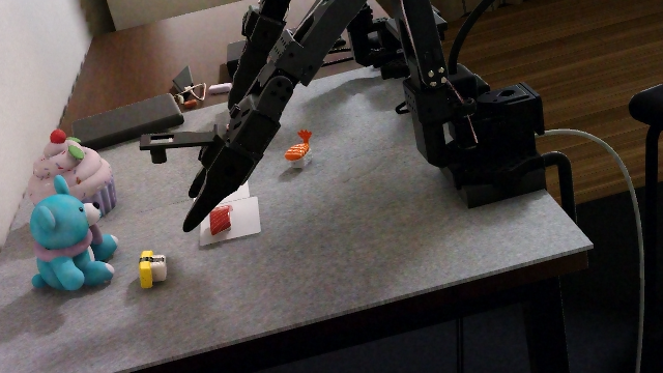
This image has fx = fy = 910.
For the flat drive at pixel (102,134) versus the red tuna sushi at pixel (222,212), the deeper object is the flat drive.
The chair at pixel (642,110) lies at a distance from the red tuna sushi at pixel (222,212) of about 98 cm.
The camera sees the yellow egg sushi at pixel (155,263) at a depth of 85 cm.
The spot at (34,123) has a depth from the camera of 131 cm.
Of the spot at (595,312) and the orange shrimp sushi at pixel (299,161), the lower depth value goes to the orange shrimp sushi at pixel (299,161).
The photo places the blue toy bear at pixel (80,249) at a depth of 86 cm.
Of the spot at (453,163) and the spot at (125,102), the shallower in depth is the spot at (453,163).
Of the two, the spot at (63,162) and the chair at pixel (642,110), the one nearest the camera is the spot at (63,162).
